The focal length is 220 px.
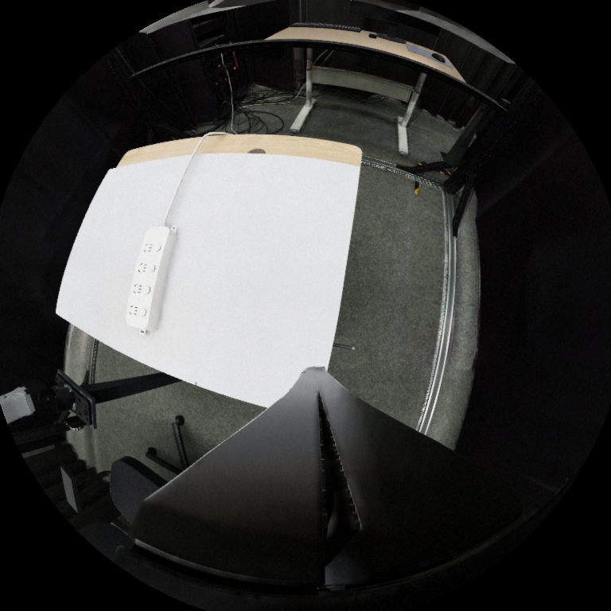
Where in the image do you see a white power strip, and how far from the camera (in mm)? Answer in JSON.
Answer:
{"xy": [143, 305], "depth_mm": 333}

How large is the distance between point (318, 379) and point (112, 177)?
83.8 cm

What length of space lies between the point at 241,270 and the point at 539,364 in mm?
1110

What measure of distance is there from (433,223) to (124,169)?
1.48 metres

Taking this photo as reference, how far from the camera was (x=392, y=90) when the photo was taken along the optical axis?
913 mm

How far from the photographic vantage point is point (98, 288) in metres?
0.37

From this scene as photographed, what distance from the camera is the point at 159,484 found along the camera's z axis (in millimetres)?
475

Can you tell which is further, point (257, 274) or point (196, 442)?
point (196, 442)

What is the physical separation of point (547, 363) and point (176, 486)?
108.2 cm

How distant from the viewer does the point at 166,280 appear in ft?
1.22

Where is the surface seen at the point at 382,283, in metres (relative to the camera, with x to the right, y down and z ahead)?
(0.379, -0.108, 1.045)

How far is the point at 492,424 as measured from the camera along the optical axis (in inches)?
26.36

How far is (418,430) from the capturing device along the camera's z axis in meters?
0.88

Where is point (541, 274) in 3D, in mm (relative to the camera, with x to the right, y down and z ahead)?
(1015, -135, 552)

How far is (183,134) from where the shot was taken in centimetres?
105.6

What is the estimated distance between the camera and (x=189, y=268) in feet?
1.23

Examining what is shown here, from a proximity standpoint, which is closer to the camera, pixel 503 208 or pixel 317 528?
pixel 317 528

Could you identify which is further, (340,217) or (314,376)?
(340,217)
